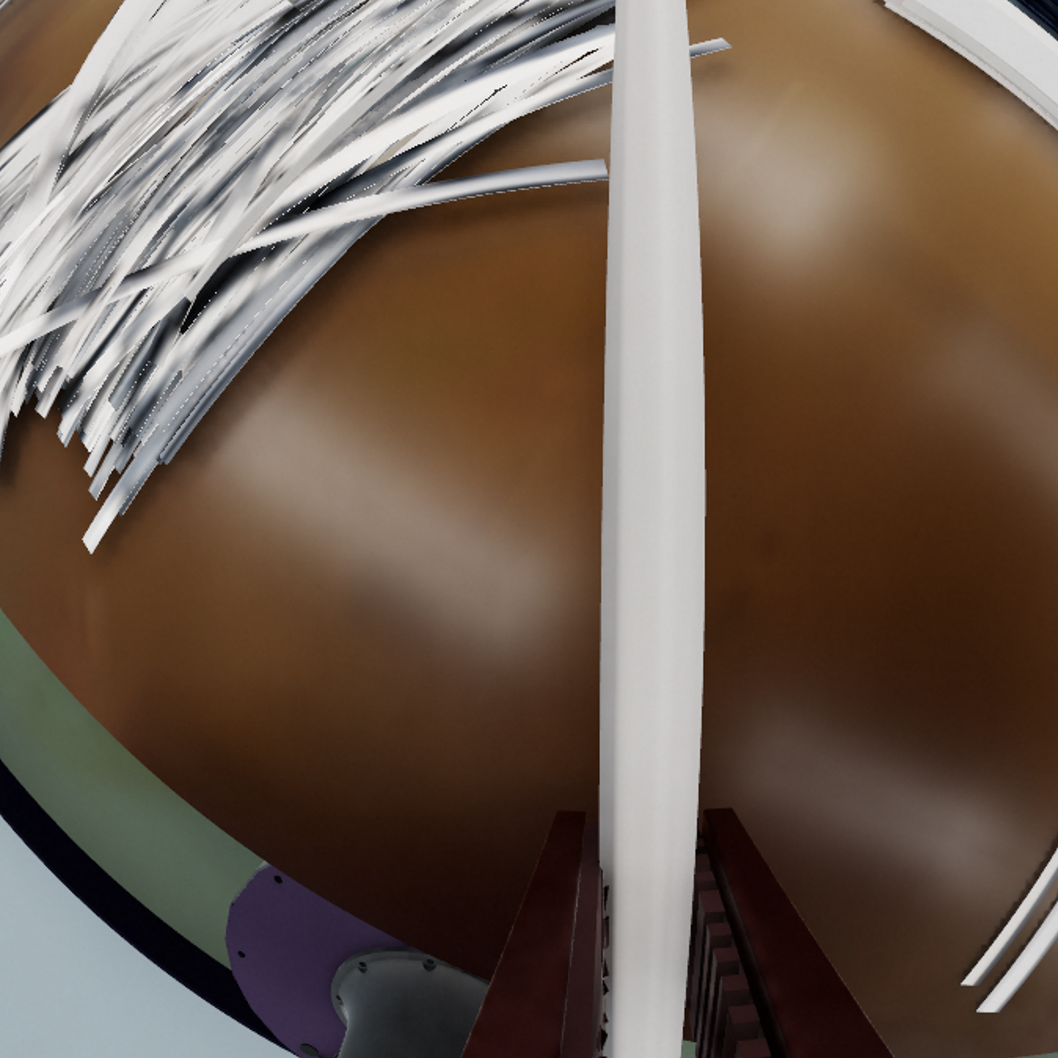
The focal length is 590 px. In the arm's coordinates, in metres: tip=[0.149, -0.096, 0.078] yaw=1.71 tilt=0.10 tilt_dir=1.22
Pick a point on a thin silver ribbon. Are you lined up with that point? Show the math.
Thin silver ribbon: pixel (193, 284)
Spot straight below the gripper: (617, 771)
Error right in the image ≈ -0.081 m
Error up in the image ≈ 0.091 m
Image right, in the arm's axes = (cos(yaw), sin(yaw)) = (cos(1.71), sin(1.71)) = (-0.139, 0.990)
Image up, in the arm's axes = (-sin(yaw), cos(yaw)) = (-0.990, -0.139)
Move = error right * image right + error up * image up = -0.081 * (-0.139, 0.990) + 0.091 * (-0.990, -0.139) = (-0.079, -0.093) m
New position = tip + move = (0.149, -0.096) + (-0.079, -0.093) = (0.070, -0.189) m
Length of the move = sqrt((-0.079)^2 + (-0.093)^2) = 0.122 m
Lined up (within 0.02 m)? 0.122 >= 0.02, so no
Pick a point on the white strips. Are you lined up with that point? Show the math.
White strips: pixel (994, 35)
Spot straight below the gripper: (617, 771)
Error right in the image ≈ 0.114 m
Error up in the image ≈ 0.190 m
Image right, in the arm's axes = (cos(yaw), sin(yaw)) = (cos(1.71), sin(1.71)) = (-0.139, 0.990)
Image up, in the arm's axes = (-sin(yaw), cos(yaw)) = (-0.990, -0.139)
Move = error right * image right + error up * image up = 0.114 * (-0.139, 0.990) + 0.190 * (-0.990, -0.139) = (-0.204, 0.086) m
New position = tip + move = (0.149, -0.096) + (-0.204, 0.086) = (-0.055, -0.010) m
Length of the move = sqrt((-0.204)^2 + 0.086^2) = 0.221 m
Lined up (within 0.02 m)? 0.221 >= 0.02, so no
